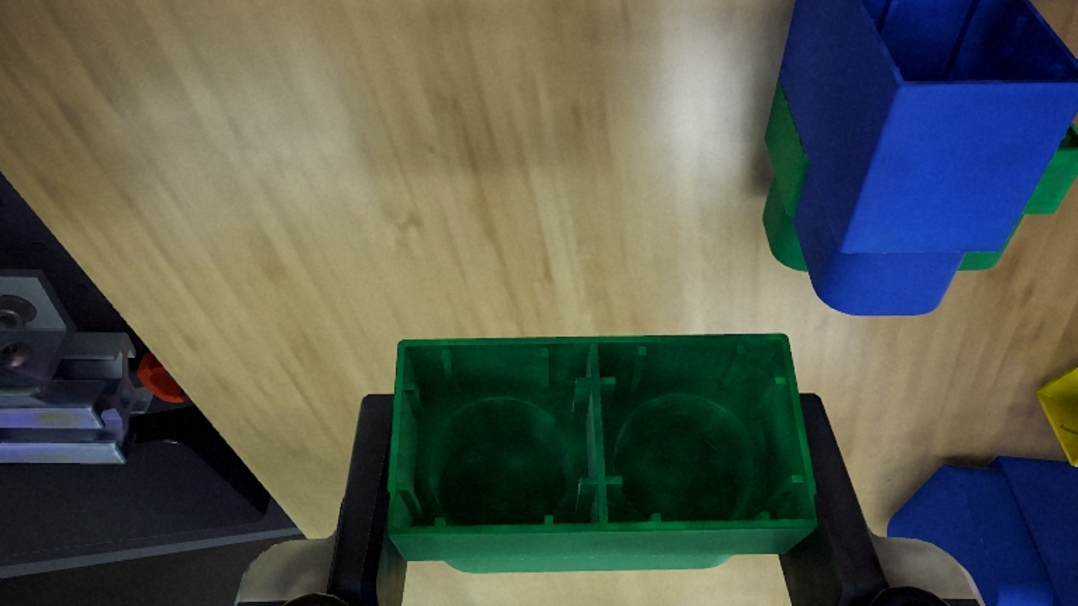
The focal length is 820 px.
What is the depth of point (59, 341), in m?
0.358
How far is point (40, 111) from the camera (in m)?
0.211
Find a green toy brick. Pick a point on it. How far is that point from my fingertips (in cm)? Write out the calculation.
Where the fingertips would meet: at (590, 417), depth ≈ 14.7 cm
Green toy brick: at (521, 445), depth ≈ 16.0 cm
Forward = object depth - fingertip depth = 16.0 - 14.7 = 1.3 cm
Right of the fingertips ≈ -1.3 cm
Down from the fingertips ≈ 0.7 cm
Straight-line distance = √(forward² + right² + down²) = √(1.3² + (-1.3)² + 0.7²) = 2.0 cm
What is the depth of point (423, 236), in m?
0.242
